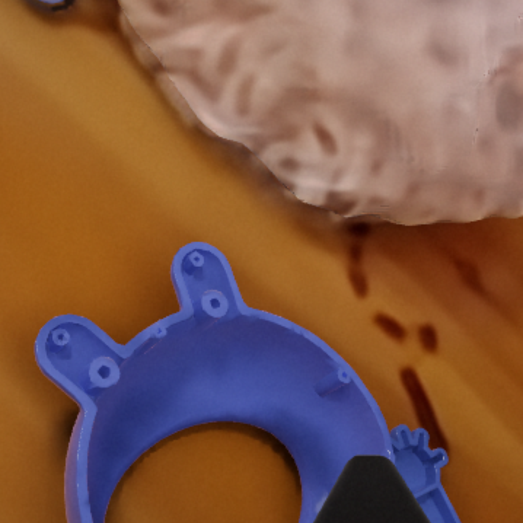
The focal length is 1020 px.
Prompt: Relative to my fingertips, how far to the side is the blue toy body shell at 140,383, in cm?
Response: My estimate is 4.1 centimetres to the left.

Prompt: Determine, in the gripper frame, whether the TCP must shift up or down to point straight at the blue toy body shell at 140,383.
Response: Shift down.

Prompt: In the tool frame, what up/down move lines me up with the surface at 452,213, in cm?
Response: Move the gripper 2.2 centimetres down.

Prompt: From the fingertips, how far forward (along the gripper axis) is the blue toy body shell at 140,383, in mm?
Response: 63 millimetres in the pointing direction.

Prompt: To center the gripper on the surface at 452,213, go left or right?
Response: Easy: right.

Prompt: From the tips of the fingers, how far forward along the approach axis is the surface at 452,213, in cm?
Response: Roughly 12.4 centimetres.

